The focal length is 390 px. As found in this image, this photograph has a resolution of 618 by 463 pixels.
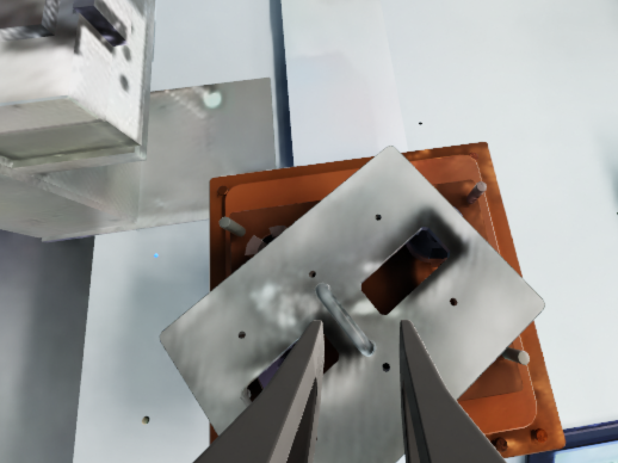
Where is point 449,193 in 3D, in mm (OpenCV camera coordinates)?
(84, -23, 220)

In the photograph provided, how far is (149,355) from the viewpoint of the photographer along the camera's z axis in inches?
17.02

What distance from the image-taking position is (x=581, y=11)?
419mm

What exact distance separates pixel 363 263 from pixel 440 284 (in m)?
0.037

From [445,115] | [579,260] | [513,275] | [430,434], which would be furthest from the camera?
[445,115]

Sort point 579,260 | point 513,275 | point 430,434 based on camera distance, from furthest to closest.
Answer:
point 579,260, point 513,275, point 430,434

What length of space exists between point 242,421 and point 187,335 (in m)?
0.122

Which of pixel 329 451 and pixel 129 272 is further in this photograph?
pixel 129 272

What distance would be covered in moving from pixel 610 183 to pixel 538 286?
0.145 meters

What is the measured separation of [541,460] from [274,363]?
1.066 ft

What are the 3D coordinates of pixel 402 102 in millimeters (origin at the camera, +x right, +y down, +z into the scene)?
(113, -156, 437)

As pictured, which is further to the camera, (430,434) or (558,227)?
(558,227)

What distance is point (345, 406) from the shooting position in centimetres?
18.1

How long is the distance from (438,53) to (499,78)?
3.19 inches

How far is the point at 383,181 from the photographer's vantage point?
19.4cm

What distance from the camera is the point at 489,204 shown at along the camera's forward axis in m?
0.259

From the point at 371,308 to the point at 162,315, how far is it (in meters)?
0.305

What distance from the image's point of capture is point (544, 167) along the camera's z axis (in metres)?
0.394

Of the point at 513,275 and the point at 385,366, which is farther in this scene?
the point at 385,366

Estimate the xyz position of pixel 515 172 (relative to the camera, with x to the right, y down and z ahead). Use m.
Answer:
(0.232, -0.066, 0.399)

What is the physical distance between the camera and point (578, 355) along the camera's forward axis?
36.0 centimetres

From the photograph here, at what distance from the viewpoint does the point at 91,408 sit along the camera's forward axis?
43.2 cm

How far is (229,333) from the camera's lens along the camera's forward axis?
0.197 metres
